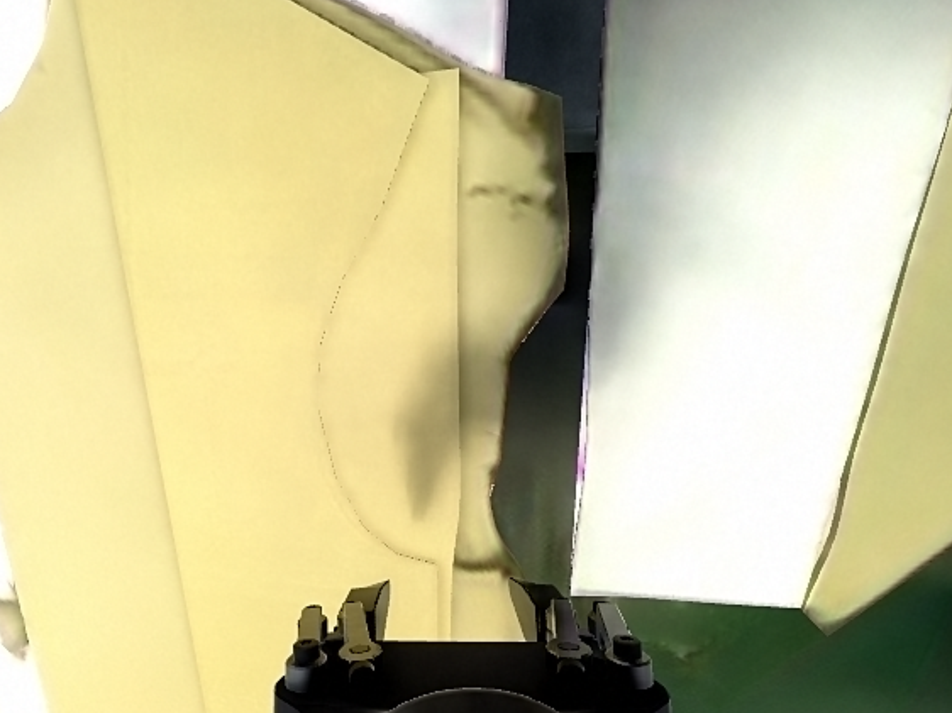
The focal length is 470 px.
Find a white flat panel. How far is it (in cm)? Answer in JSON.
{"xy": [785, 259], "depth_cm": 26.9}
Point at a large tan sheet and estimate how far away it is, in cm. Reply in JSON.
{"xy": [356, 458], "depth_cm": 25.3}
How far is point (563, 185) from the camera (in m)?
0.198
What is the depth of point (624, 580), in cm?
36.9
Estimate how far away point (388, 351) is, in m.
0.231
